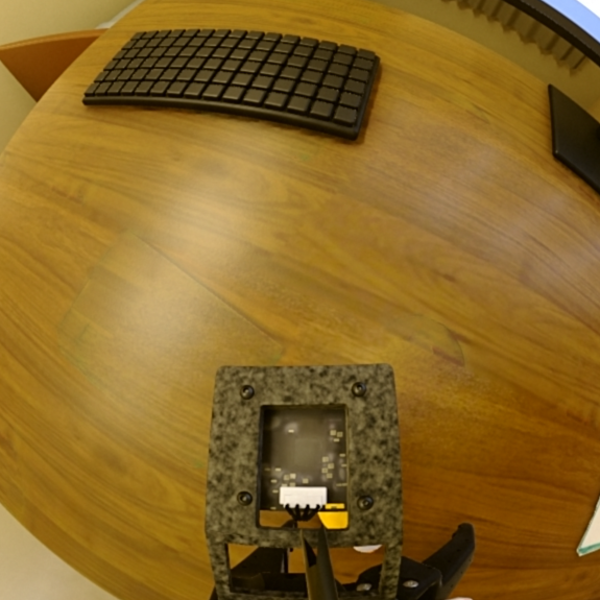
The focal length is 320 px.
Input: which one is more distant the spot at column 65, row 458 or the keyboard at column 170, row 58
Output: I'd go with the keyboard at column 170, row 58.
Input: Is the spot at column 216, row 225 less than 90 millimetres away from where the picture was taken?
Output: No
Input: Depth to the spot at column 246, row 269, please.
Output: It's roughly 209 millimetres from the lens.
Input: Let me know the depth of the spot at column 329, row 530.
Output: About 58 millimetres.
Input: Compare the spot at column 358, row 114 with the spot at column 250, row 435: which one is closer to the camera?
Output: Closer: the spot at column 250, row 435
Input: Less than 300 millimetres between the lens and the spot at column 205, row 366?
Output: Yes
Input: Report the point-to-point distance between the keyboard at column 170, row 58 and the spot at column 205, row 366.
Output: Just about 288 millimetres.
